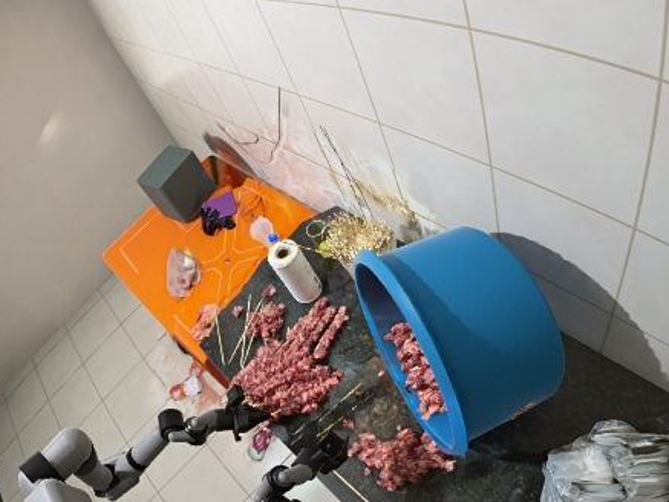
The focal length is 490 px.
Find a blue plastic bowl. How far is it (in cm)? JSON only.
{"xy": [502, 320], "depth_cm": 84.8}
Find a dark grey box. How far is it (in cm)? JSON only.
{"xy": [176, 196], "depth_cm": 199.4}
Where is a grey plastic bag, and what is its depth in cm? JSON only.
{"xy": [603, 467], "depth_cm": 84.7}
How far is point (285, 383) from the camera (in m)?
1.291
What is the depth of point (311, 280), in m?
1.468
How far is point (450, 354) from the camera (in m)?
0.817
